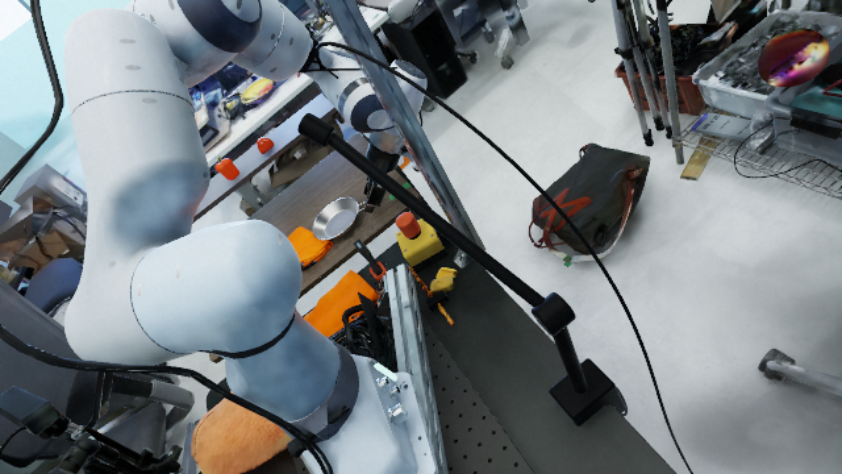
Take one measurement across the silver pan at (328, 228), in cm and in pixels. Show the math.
Real size ≈ 13.5 cm
Edge pixels: (317, 238), (355, 200)
Size in the image = √((355 - 317)² + (238 - 200)²) = 54 px
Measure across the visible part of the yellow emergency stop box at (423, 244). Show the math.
Real size ≈ 11.5 cm
Edge pixels: (404, 212), (434, 263)
Size in the image = √((434 - 404)² + (263 - 212)²) = 59 px
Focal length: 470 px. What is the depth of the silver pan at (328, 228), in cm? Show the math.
Depth = focal length × real size / size in the image = 470 × 13.5 / 54 = 117.5 cm
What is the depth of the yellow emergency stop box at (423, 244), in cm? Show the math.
Depth = focal length × real size / size in the image = 470 × 11.5 / 59 = 91.6 cm
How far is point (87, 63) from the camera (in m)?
0.437
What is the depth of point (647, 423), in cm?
124.8
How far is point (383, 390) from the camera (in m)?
0.624
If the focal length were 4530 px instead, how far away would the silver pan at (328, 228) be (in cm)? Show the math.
Depth = focal length × real size / size in the image = 4530 × 13.5 / 54 = 1132.5 cm
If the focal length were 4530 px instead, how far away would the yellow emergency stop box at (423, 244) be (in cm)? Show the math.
Depth = focal length × real size / size in the image = 4530 × 11.5 / 59 = 883.0 cm
